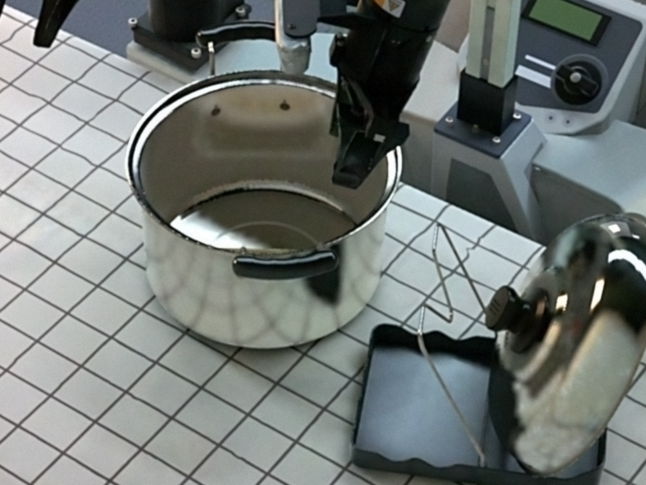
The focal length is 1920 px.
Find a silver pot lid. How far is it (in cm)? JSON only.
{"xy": [551, 317], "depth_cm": 142.4}
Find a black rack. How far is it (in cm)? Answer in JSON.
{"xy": [439, 429], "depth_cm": 153.6}
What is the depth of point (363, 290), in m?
1.600
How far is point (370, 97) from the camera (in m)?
1.387
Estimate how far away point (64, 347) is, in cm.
159.6
